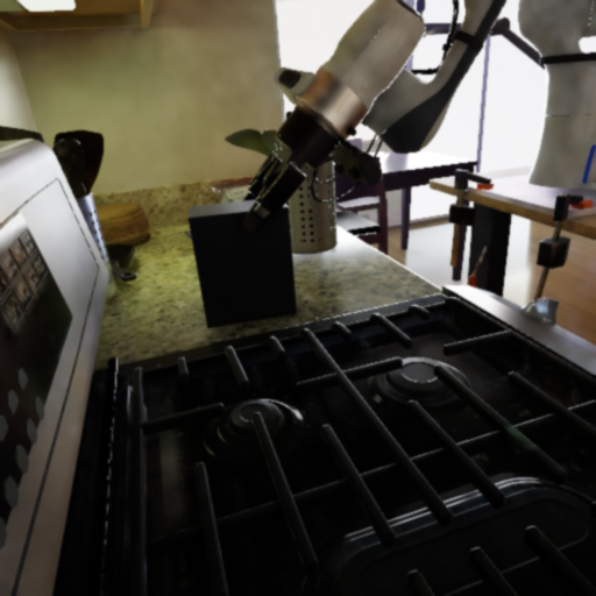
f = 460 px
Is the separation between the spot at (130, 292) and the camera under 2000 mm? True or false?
True.

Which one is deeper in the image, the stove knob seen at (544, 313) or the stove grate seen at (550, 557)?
The stove knob.

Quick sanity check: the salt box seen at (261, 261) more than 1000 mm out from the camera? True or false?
False.

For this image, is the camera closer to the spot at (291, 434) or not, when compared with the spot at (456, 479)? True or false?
False.

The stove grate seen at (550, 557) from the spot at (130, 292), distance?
726 mm.

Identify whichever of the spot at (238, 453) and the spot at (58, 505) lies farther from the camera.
The spot at (238, 453).

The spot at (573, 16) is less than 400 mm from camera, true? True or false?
False.

